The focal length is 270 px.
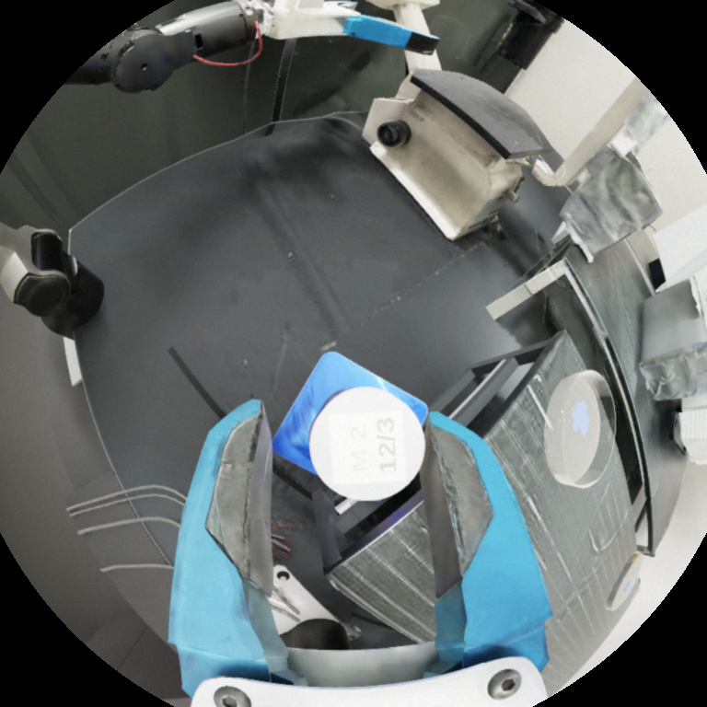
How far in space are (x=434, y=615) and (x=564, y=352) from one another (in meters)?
0.217

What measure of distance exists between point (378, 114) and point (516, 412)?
46.2 centimetres

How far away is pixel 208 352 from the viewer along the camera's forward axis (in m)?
0.272

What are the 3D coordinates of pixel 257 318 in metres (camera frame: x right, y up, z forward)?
(-0.107, 0.038, 0.290)

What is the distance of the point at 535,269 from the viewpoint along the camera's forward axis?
38.2 cm

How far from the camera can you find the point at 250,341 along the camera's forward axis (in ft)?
0.931

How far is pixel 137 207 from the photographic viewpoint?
0.940 ft

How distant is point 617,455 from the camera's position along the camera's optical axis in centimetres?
17.1

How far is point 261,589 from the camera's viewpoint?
52 millimetres

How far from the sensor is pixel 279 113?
14.54 inches

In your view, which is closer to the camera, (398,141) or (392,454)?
(392,454)

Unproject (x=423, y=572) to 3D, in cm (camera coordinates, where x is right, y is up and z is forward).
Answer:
(4.2, -12.9, 12.1)

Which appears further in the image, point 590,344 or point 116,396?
point 590,344

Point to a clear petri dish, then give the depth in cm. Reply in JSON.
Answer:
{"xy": [582, 461], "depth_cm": 15.6}

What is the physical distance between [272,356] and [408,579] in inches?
9.52

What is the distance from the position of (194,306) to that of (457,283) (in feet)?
1.117

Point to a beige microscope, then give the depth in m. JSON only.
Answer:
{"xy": [434, 122], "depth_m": 0.264}

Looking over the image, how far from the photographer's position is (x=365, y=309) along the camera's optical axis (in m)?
0.316

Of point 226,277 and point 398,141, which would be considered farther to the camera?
point 398,141
